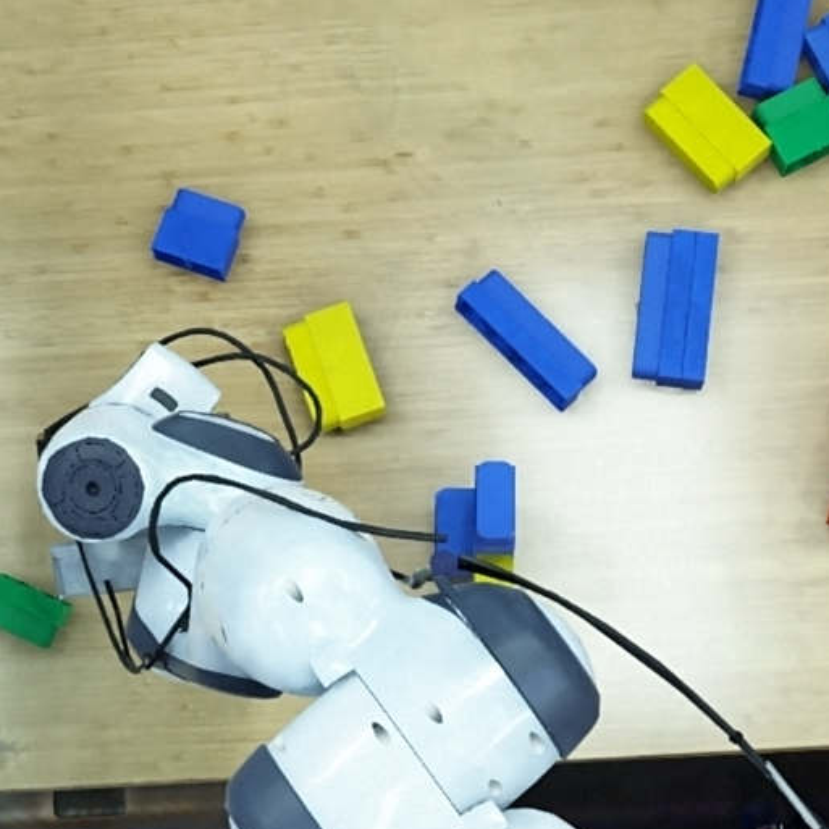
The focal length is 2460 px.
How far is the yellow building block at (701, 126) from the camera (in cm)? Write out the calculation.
Real size ≈ 9.8 cm
Edges: (664, 87), (746, 173)
Apparent size = √((746 - 664)² + (173 - 87)²) = 119 px
Depth = focal length × real size / apparent size = 2460 × 9.8 / 119 = 202.6 cm
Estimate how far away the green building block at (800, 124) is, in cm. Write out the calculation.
Real size ≈ 6.5 cm
Edges: (784, 90), (818, 159)
Apparent size = √((818 - 784)² + (159 - 90)²) = 77 px
Depth = focal length × real size / apparent size = 2460 × 6.5 / 77 = 207.7 cm
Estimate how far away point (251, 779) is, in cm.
132.2
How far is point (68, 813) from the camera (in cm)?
271.9
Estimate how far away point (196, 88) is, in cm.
210.2
